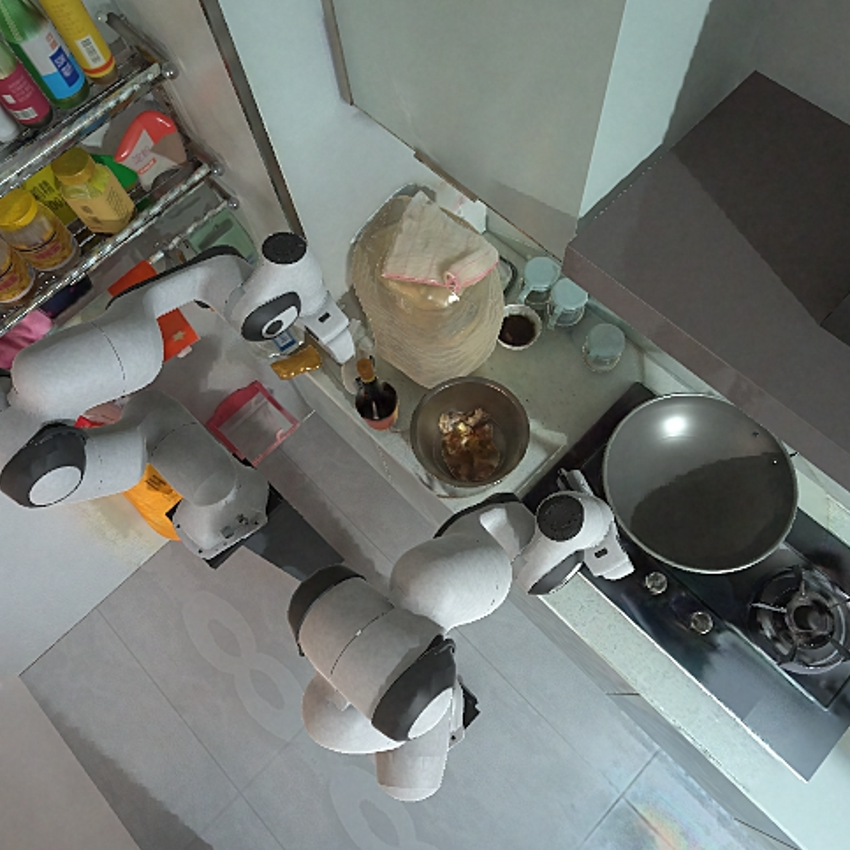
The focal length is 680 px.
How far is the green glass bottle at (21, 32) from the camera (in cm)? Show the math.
Physical size ≈ 6.5 cm
Edges: (7, 43), (46, 15)
Size in the image = √((46 - 7)² + (43 - 15)²) = 48 px
Distance = focal length × physical size / size in the image = 680 × 6.5 / 48 = 92.1 cm
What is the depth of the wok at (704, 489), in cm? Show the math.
Physical size ≈ 35.4 cm
Edges: (619, 424), (778, 545)
Size in the image = √((778 - 619)² + (545 - 424)²) = 200 px
Distance = focal length × physical size / size in the image = 680 × 35.4 / 200 = 120.4 cm
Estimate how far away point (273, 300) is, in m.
1.066
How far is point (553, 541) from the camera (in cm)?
99.2
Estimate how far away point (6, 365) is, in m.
1.209
